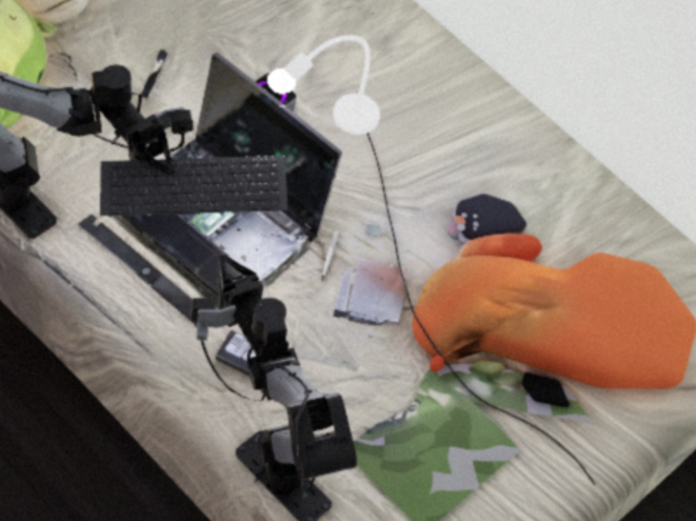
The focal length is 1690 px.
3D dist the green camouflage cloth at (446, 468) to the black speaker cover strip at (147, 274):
69 cm.
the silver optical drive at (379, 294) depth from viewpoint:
333 cm.
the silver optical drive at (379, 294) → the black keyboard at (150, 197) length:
53 cm.
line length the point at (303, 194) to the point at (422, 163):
32 cm.
